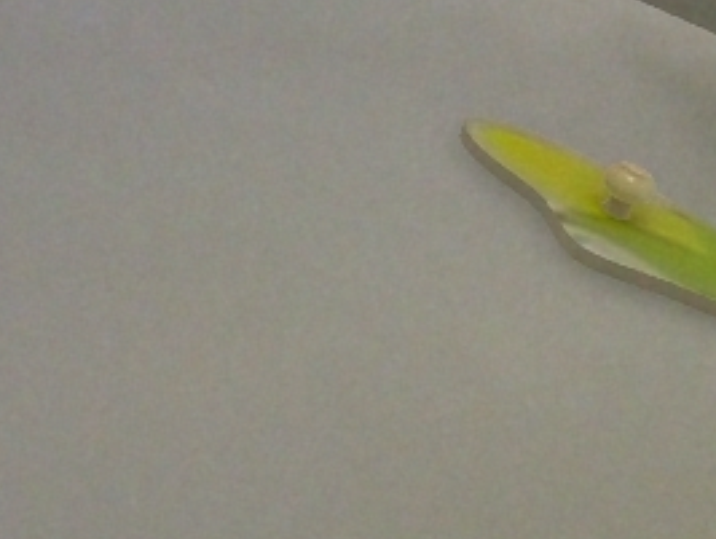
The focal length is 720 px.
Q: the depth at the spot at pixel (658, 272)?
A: About 5.2 in.
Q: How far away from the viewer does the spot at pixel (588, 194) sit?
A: About 6.0 in.
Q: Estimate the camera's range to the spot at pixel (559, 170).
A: About 6.3 in.
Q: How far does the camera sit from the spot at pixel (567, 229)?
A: About 5.4 in.
